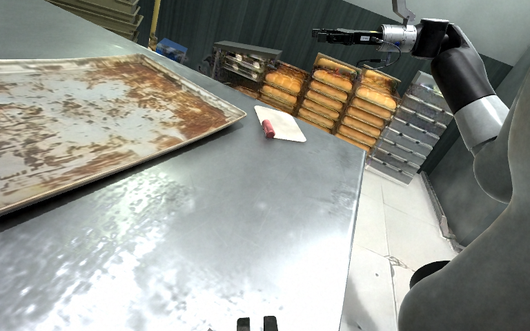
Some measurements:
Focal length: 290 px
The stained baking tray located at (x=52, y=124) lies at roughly 38.7 centimeters from the camera.
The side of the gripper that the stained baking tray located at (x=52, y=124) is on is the left.
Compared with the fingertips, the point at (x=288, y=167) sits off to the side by 7.0 centimeters right.
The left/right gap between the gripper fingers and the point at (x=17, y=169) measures 24.6 centimeters left.
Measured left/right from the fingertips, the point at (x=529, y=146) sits 22.5 centimeters right.
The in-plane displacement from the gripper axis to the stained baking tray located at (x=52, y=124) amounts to 26.5 centimeters left and 12.0 centimeters up.
